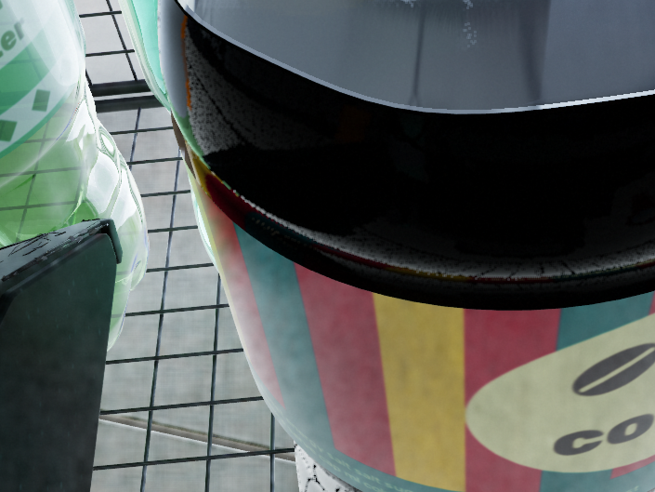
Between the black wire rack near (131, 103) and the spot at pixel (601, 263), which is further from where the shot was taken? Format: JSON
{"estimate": "black wire rack near (131, 103)"}
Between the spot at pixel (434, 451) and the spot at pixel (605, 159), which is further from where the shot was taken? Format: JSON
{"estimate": "spot at pixel (434, 451)"}
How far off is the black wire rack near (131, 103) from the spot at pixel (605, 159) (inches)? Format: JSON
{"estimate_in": 8.5}
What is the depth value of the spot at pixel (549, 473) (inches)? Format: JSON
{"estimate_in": 3.5}
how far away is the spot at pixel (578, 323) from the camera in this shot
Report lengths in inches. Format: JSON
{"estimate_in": 2.8}
